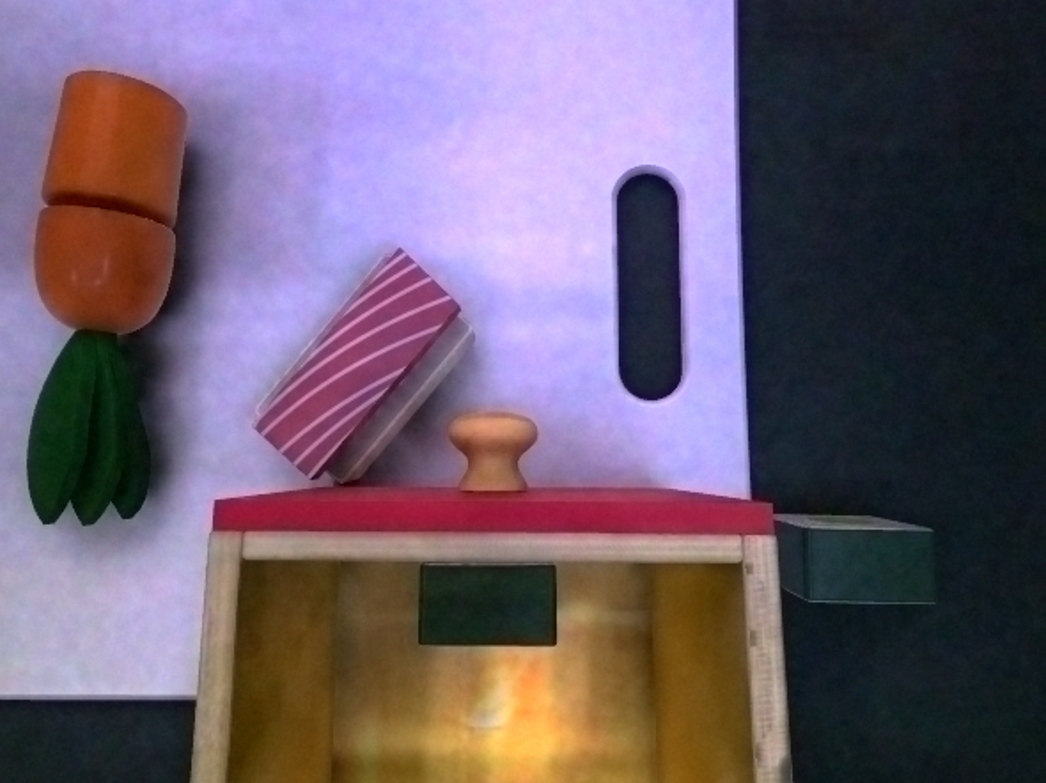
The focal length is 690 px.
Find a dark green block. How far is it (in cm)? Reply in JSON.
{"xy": [818, 548], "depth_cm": 19.6}
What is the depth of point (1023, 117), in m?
0.249
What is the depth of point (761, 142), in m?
0.248
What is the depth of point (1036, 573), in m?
0.231
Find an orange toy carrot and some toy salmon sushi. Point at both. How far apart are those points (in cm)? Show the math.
Orange toy carrot: at (78, 456), depth ≈ 20.6 cm
Toy salmon sushi: at (405, 312), depth ≈ 20.4 cm
Offset in the image plane ≈ 10.7 cm
Depth offset = 20.6 - 20.4 = 0.2 cm
Distance = sqrt(offset in the image plane^2 + depth offset^2) = sqrt(10.7^2 + 0.2^2) = 10.7 cm
